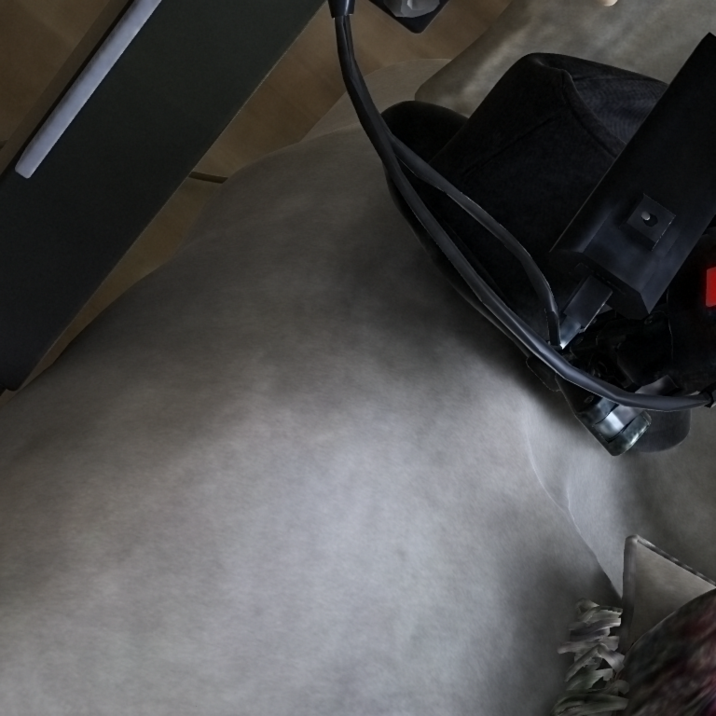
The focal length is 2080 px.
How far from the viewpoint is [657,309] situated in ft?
3.027

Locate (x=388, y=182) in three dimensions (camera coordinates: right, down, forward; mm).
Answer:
(15, -84, 1000)

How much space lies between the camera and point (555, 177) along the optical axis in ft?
3.219

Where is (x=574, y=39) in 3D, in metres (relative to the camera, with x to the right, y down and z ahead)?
(0.138, -0.203, 1.325)

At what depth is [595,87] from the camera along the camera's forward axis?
105.5 centimetres

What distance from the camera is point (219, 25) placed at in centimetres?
83.4

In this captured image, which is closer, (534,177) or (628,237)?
(628,237)

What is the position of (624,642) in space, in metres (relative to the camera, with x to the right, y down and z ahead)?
(0.118, 0.126, 0.923)

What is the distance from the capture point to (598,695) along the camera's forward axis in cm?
86.9

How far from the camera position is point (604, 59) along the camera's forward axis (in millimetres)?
1315

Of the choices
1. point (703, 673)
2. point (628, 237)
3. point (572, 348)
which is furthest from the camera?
point (572, 348)

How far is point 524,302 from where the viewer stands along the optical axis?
3.305 feet

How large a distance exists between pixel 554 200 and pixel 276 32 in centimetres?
20.4

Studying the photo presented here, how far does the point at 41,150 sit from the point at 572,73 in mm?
516

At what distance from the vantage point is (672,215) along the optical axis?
2.623 ft

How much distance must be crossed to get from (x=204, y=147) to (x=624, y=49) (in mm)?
522

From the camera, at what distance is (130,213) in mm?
881

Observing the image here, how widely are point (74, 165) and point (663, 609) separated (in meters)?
0.332

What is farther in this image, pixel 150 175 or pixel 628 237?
pixel 150 175

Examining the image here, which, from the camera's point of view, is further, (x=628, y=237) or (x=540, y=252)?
(x=540, y=252)

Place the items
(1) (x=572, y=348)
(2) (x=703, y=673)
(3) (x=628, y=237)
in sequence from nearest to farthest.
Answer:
(3) (x=628, y=237) → (2) (x=703, y=673) → (1) (x=572, y=348)

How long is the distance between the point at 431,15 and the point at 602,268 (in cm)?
20.3

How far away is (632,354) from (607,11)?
0.483 metres
